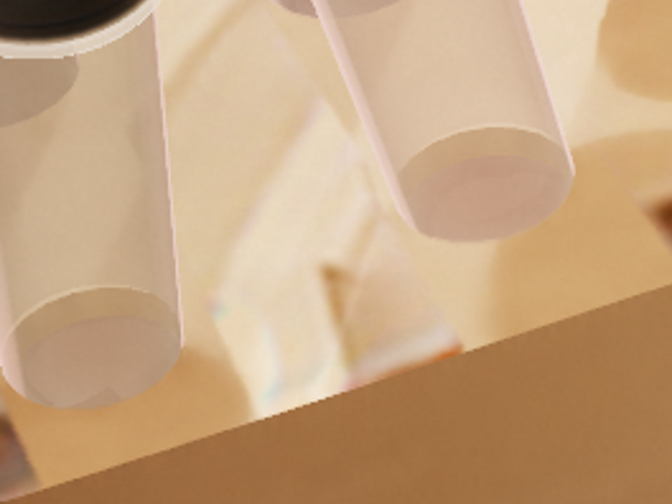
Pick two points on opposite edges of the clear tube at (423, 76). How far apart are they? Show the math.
True size: about 2.2 cm
Edge pixels: (354, 104), (531, 33)
Size in pixels = sqrt((531 - 354)^2 + (104 - 33)^2) = 191 px
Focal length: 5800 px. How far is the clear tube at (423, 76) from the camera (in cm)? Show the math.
Depth = focal length * true size / size in pixels = 5800 * 2.2 / 191 = 66.8 cm
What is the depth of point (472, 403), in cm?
68.2
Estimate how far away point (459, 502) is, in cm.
69.2
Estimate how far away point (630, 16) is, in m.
0.719
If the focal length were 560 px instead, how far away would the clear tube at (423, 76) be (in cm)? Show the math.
Depth = focal length * true size / size in pixels = 560 * 2.2 / 191 = 6.5 cm
